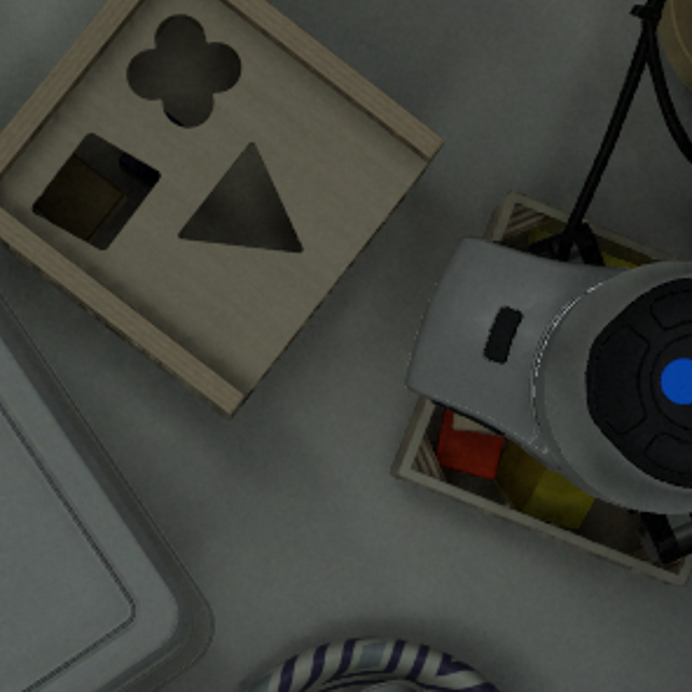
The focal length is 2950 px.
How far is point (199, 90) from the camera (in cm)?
130.3
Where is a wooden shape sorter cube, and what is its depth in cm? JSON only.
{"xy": [267, 202], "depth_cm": 130.3}
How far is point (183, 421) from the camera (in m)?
1.30
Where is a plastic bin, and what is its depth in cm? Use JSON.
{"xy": [150, 674], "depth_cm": 117.1}
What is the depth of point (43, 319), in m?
1.29
